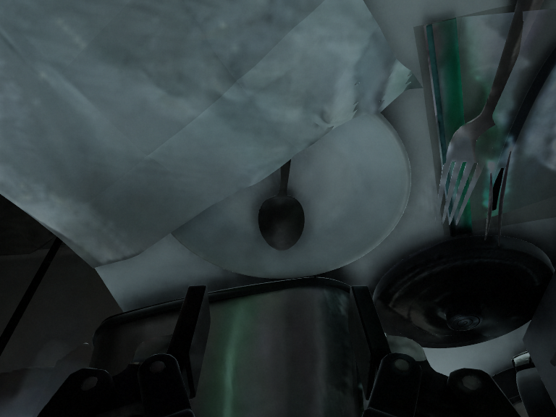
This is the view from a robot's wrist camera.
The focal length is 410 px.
Q1. Is the spot at column 443, row 356 farther from the camera than the silver fork at column 468, row 137? Write 1 for yes and 0 for no.
A1. 1

Q2. Is the spot at column 248, row 247 farther from the camera than the spot at column 348, row 402? Write 1 for yes and 0 for no.
A2. 1

Q3. Is the spot at column 326, row 349 farther from the camera than the spot at column 240, row 17? Write 1 for yes and 0 for no.
A3. 1

Q4. Is the spot at column 216, row 288 farther from the camera than the spoon at column 280, row 216? Write 1 for yes and 0 for no.
A4. 1

Q5. If I drew a straight line from the silver fork at column 468, row 137 to the spot at column 348, row 402, how long would it be?
A5. 187 millimetres.

Q6. From this vantage point, how far off is the spot at column 121, row 135?
A6. 232 millimetres.

Q7. Measure the straight-line distance from the spoon at column 280, row 216 to the spot at column 248, row 247.
A7. 39 millimetres.

